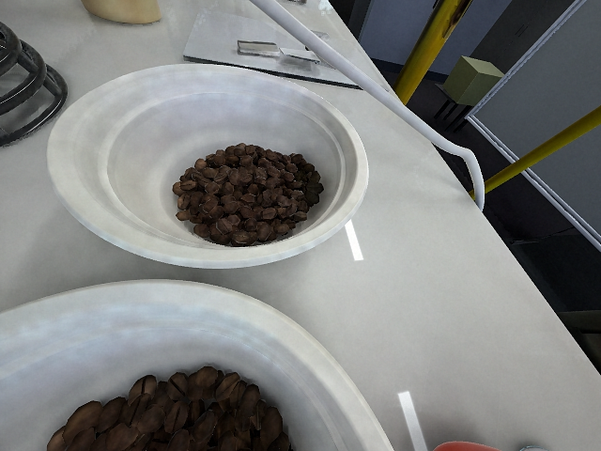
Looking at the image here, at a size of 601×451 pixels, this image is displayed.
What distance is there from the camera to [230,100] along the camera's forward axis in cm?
14.3

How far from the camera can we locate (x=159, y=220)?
0.095 m

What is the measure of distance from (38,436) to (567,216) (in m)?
2.111

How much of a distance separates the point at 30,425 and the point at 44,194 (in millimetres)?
127

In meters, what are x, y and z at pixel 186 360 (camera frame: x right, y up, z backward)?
(-0.052, -0.061, -0.083)

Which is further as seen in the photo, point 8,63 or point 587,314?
point 587,314

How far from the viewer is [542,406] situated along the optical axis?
11.2cm

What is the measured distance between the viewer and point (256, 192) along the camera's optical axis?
12.3 cm

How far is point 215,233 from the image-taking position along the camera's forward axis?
0.109 meters

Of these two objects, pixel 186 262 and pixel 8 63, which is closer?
pixel 186 262

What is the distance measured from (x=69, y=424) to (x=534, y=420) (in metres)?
0.228

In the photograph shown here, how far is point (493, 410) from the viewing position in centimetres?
10.6

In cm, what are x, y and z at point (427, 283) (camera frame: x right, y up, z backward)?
(9.7, -4.4, -13.9)

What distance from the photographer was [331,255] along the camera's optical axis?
13.5cm

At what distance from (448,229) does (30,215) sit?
1.010 feet

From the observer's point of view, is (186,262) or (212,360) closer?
(186,262)

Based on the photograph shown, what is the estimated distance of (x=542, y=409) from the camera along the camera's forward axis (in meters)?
0.111
